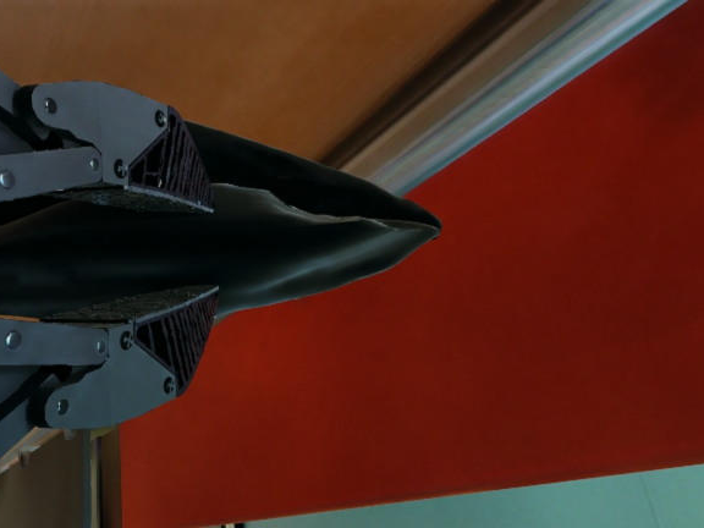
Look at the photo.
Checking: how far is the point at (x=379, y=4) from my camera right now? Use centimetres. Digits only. 44.6
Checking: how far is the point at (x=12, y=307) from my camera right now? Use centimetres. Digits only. 19.7
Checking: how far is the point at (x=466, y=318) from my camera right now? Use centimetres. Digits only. 51.8
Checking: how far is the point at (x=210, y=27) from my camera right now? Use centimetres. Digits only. 43.5
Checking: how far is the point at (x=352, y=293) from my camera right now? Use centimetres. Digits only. 64.8
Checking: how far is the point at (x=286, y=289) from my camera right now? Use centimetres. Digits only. 24.6
